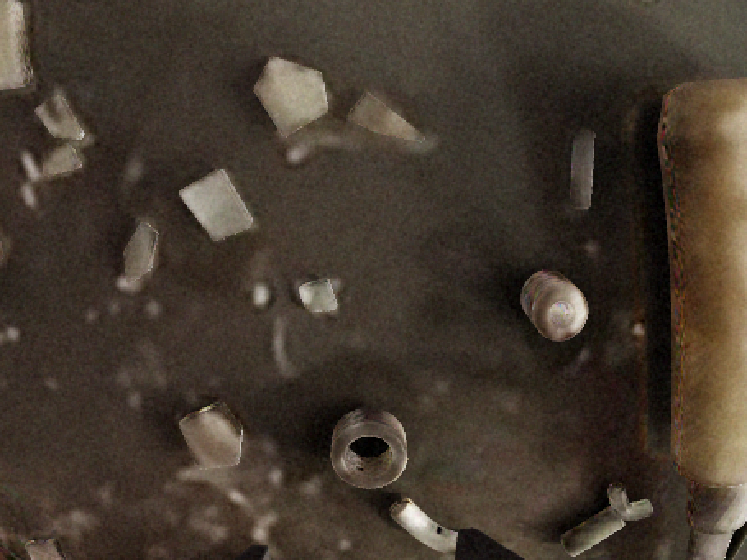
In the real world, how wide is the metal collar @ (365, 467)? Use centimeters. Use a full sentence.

The span of the metal collar @ (365, 467) from edge to edge is 1.5 cm.

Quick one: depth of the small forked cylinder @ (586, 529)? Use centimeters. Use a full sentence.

Relative to the camera, the small forked cylinder @ (586, 529) sits at a depth of 13.5 cm.

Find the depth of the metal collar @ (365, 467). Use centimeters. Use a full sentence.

The camera sees the metal collar @ (365, 467) at a depth of 13.1 cm.

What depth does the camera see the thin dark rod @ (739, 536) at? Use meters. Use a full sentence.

Looking through the camera, the thin dark rod @ (739, 536) is about 0.140 m away.

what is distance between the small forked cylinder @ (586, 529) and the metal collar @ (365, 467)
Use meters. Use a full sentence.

Measured point to point, the small forked cylinder @ (586, 529) and the metal collar @ (365, 467) are 0.057 m apart.

